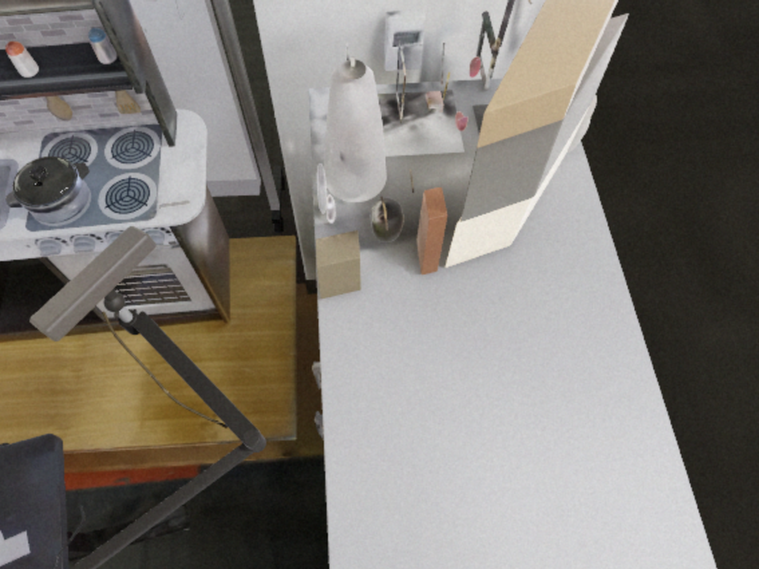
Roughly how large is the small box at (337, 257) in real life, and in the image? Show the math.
Real span ≈ 9.0 cm
Edge pixels: (336, 234), (341, 294)
Span in pixels = √((341 − 336)² + (294 − 234)²) = 60 px
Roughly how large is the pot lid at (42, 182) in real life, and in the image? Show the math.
Real span ≈ 11.5 cm
Edge pixels: (13, 182), (76, 182)
Span in pixels = 76 − 13 = 63 px
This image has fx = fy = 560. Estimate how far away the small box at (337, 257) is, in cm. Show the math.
Distance from the camera = focal length × real span ÷ span in pixels = 560 × 9.0 ÷ 60 = 84.0 cm
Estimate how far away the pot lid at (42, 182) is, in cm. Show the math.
Distance from the camera = focal length × real span ÷ span in pixels = 560 × 11.5 ÷ 63 = 102.2 cm
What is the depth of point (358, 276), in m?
0.79
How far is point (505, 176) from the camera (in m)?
0.69
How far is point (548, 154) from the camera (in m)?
0.68
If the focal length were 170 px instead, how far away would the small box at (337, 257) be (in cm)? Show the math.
Distance from the camera = focal length × real span ÷ span in pixels = 170 × 9.0 ÷ 60 = 25.5 cm
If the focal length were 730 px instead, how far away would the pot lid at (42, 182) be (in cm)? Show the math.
Distance from the camera = focal length × real span ÷ span in pixels = 730 × 11.5 ÷ 63 = 133.3 cm
